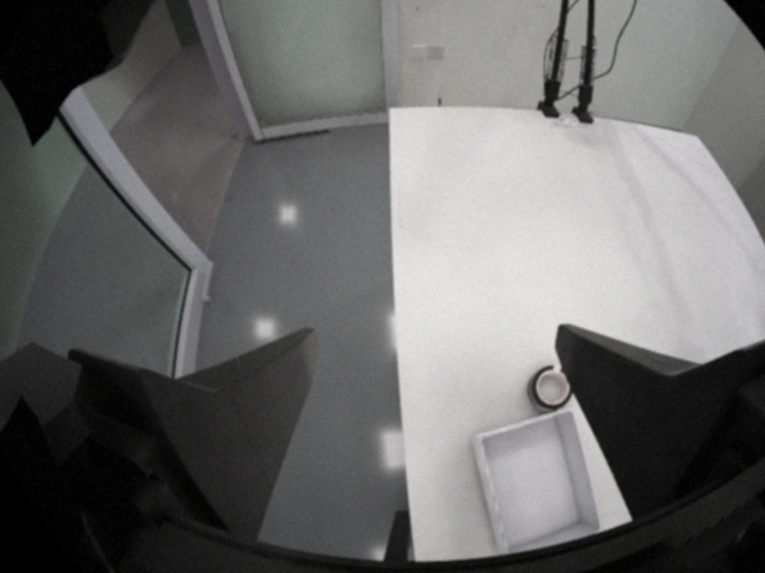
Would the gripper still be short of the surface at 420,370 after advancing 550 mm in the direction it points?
no
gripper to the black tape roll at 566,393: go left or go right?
Right for the black tape roll at 566,393.
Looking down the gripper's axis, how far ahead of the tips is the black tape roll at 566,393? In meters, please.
About 0.179 m.
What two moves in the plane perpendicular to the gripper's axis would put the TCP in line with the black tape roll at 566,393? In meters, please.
Move the gripper 0.165 m right and 0.181 m down.
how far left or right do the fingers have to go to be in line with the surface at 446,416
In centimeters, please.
Close to 2.3 cm right.
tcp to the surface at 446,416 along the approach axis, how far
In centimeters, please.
Estimated 18.3 cm.
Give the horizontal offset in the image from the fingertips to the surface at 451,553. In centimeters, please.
From here, 2.5 cm right.
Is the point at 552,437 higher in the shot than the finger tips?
No.
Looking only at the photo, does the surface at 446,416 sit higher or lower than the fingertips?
The surface at 446,416 is lower in the photo.
